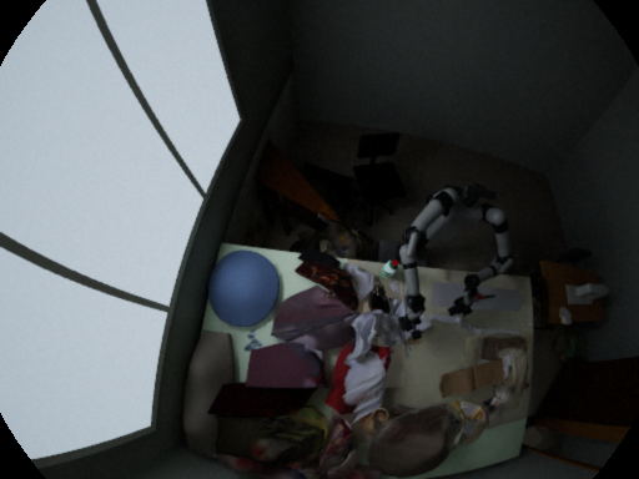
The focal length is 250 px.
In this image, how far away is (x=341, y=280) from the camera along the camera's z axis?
51.04 inches

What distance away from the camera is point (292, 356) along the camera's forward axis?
109.5 cm

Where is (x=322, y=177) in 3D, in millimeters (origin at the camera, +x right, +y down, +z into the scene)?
(34, -664, 2640)

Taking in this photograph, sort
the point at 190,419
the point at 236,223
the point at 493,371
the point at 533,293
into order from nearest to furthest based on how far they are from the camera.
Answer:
the point at 190,419 < the point at 493,371 < the point at 236,223 < the point at 533,293

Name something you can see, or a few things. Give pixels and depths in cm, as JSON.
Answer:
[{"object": "yellow-green cloth", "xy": [317, 419], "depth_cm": 96.6}, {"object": "dark floral cloth", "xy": [328, 273], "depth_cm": 133.1}, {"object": "wide light grey strip", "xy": [504, 296], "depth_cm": 131.2}, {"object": "mauve cloth", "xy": [311, 367], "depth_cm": 105.9}]

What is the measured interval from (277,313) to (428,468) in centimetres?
127.4

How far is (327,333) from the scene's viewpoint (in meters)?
1.185

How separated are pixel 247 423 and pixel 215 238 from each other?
104.8 cm

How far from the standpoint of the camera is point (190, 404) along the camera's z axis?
0.962 m

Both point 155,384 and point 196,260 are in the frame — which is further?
point 196,260

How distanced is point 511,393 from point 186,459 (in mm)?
1935

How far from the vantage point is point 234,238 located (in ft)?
5.559

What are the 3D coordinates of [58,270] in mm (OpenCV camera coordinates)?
(-694, 81, 400)

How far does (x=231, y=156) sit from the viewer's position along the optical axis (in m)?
1.454

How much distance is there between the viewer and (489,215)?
3.436 feet

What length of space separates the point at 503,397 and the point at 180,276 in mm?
1961

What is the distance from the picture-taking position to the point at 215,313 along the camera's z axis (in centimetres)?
127.3

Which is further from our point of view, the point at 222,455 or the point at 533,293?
the point at 533,293
